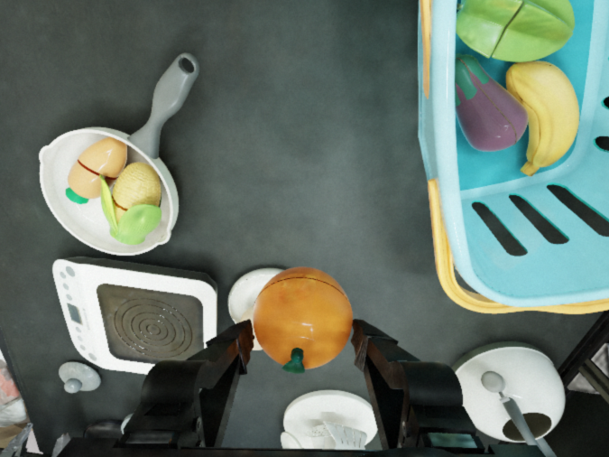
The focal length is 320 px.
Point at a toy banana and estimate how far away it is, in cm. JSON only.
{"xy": [546, 134], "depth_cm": 25.0}
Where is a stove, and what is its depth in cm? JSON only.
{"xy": [126, 338], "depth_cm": 37.1}
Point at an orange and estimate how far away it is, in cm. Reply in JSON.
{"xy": [324, 315], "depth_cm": 16.6}
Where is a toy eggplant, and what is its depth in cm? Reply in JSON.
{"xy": [486, 119], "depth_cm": 23.8}
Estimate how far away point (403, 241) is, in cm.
33.3
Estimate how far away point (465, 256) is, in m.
0.192
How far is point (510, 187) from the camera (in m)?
0.296
